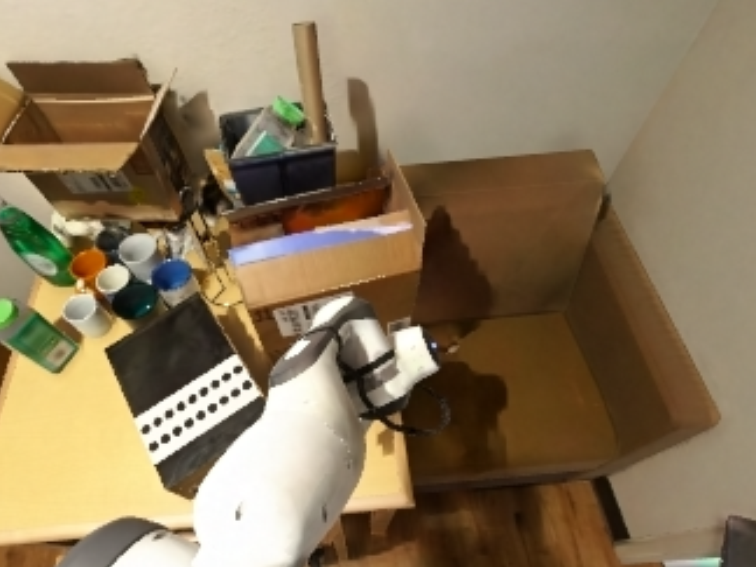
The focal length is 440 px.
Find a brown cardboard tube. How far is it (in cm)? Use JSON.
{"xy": [309, 66], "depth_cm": 80.0}
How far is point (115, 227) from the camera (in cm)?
111.3
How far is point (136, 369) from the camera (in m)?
0.870
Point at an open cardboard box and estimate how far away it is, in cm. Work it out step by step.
Pixel: (82, 148)
Edge pixels: (66, 60), (72, 218)
Size in the image = √((72 − 66)² + (218 − 60)²) = 158 px
Physical size ≈ 34.7 cm
Depth = focal length × physical size / size in the image = 440 × 34.7 / 158 = 96.6 cm
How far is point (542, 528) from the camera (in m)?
1.535
